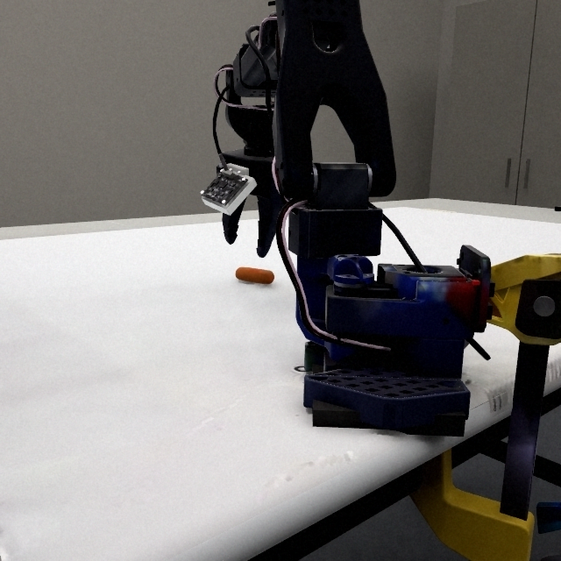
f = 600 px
### Which is farther from the spot the photo was taken from, the point at (463, 220) or the point at (336, 326)?
The point at (463, 220).

### Which is nearer in depth, the point at (155, 490) or the point at (215, 231)?
The point at (155, 490).

### Could you check which is nearer to the camera, the point at (247, 420) or the point at (163, 265)?
The point at (247, 420).

### Guess how far the point at (338, 356) is from the lens.
0.346 m.

### What's the length of the vector from the point at (155, 490) to the point at (336, 326)?
0.132 m.

